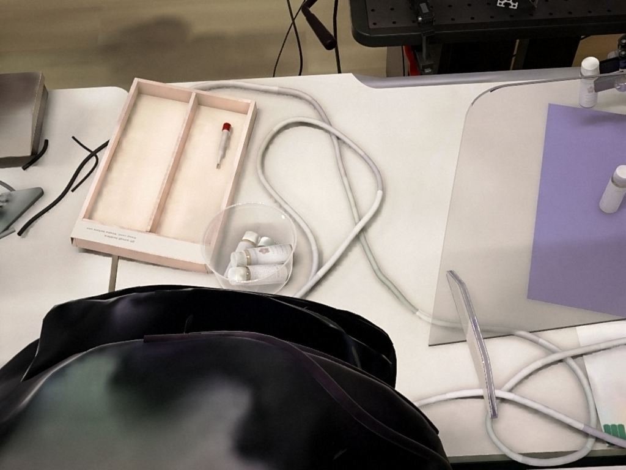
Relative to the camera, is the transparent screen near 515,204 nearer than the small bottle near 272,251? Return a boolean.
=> true
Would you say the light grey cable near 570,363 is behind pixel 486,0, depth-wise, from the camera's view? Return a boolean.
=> false
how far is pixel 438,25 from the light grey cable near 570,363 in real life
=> approximately 55.6 cm
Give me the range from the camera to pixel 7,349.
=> approximately 95.9 cm
